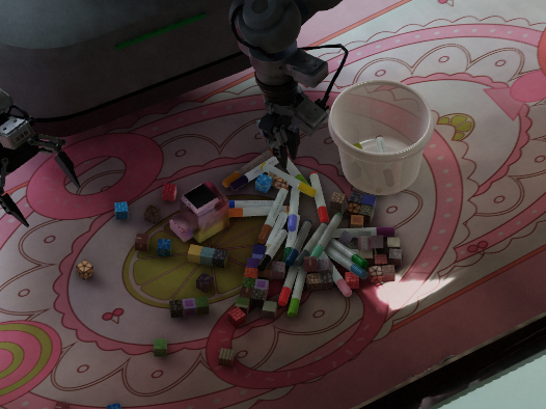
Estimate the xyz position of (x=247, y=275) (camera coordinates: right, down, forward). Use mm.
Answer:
(-40, 111, 4406)

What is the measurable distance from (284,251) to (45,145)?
45.1 centimetres

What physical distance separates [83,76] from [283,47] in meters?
0.373

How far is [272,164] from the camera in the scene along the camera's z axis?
4566 mm

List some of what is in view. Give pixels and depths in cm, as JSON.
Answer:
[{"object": "white bucket", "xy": [384, 171], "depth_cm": 447.5}, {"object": "pink toy box", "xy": [209, 220], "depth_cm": 444.8}]

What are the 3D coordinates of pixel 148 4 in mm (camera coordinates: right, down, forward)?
(-196, -316, 4473)

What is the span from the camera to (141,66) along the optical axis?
452.7 centimetres

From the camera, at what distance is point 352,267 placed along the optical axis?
14.440 feet

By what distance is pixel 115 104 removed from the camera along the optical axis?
4555 mm

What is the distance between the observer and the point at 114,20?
445.3 cm

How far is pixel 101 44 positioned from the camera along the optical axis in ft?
14.601

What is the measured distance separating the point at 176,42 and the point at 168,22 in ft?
0.158

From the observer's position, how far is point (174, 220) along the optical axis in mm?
4468

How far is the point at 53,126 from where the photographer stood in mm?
4533

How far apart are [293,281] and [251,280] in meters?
0.066
